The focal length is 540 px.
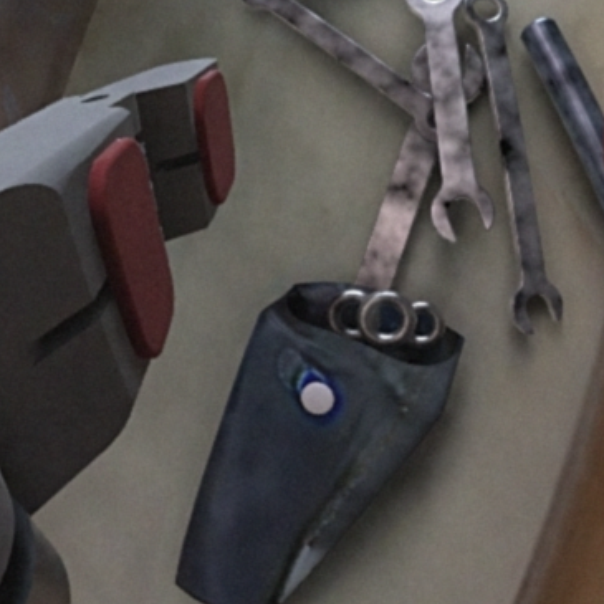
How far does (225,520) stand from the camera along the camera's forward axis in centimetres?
21.9

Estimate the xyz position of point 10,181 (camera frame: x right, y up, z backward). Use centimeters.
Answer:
(-3.3, 1.2, -5.3)

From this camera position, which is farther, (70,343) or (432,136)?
(432,136)

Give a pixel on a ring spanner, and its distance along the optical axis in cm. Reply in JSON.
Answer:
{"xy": [505, 113], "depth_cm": 19.6}

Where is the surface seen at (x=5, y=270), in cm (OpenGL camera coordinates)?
(-3.2, 0.2, -5.3)

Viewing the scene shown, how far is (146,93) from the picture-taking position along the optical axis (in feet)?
0.338

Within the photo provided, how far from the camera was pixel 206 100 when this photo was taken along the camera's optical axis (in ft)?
0.373

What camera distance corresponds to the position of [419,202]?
210 millimetres

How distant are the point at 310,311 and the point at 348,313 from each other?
0.61 inches

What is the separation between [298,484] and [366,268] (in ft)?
0.300

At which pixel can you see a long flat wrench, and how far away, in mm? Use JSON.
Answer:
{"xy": [412, 166], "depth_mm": 209}

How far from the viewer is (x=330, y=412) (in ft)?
0.651

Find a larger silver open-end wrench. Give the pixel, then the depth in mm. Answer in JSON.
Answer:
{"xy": [441, 48], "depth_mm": 194}

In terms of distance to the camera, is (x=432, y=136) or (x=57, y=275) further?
(x=432, y=136)

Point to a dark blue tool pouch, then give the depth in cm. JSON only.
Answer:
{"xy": [326, 373], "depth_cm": 19.7}

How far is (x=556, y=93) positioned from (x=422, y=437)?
0.147m

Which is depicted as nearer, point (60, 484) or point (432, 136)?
point (60, 484)

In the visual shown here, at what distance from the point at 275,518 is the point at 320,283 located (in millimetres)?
100

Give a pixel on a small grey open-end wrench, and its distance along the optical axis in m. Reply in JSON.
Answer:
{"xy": [373, 70], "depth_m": 0.207}

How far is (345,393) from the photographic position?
0.645 ft

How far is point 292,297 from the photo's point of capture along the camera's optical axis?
21.8cm

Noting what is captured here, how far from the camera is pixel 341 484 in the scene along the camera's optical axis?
0.666 feet
